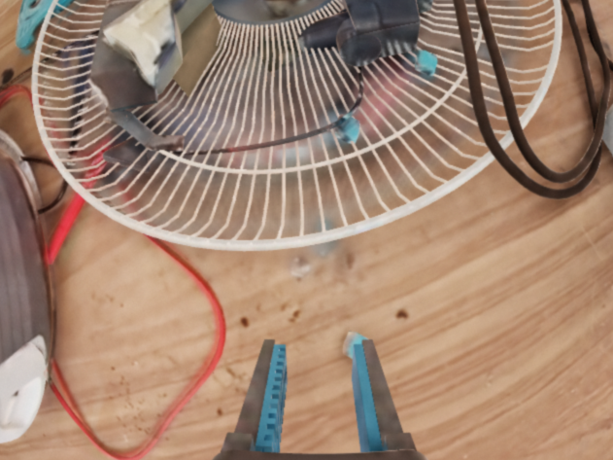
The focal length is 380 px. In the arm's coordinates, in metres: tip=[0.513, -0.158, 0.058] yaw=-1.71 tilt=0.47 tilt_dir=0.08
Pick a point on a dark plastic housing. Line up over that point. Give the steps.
Dark plastic housing: at (382, 26)
Spot straight below the gripper: (329, 345)
Offset right in the image ~ 0.030 m
Offset up in the image ~ 0.150 m
Image right, in the arm's axes = (cos(yaw), sin(yaw)) = (cos(-1.71), sin(-1.71)) = (-0.139, -0.990)
Image up, in the arm's axes = (-sin(yaw), cos(yaw)) = (0.990, -0.139)
Move = offset right * image right + offset up * image up = 0.030 * (-0.139, -0.990) + 0.150 * (0.990, -0.139) = (0.144, -0.051) m
New position = tip + move = (0.513, -0.158) + (0.144, -0.051) = (0.657, -0.209) m
Length of the move = sqrt(0.144**2 + (-0.051)**2) = 0.153 m
Lined up already (within 0.02 m)? 0.153 >= 0.02, so no
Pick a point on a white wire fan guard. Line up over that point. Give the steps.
White wire fan guard: at (234, 9)
Spot straight below the gripper: (329, 345)
Offset right in the image ~ -0.051 m
Offset up in the image ~ 0.176 m
Image right, in the arm's axes = (cos(yaw), sin(yaw)) = (cos(-1.71), sin(-1.71)) = (-0.139, -0.990)
Image up, in the arm's axes = (-sin(yaw), cos(yaw)) = (0.990, -0.139)
Move = offset right * image right + offset up * image up = -0.051 * (-0.139, -0.990) + 0.176 * (0.990, -0.139) = (0.181, 0.026) m
New position = tip + move = (0.513, -0.158) + (0.181, 0.026) = (0.694, -0.132) m
Length of the move = sqrt(0.181**2 + 0.026**2) = 0.183 m
Lined up already (within 0.02 m)? 0.183 >= 0.02, so no
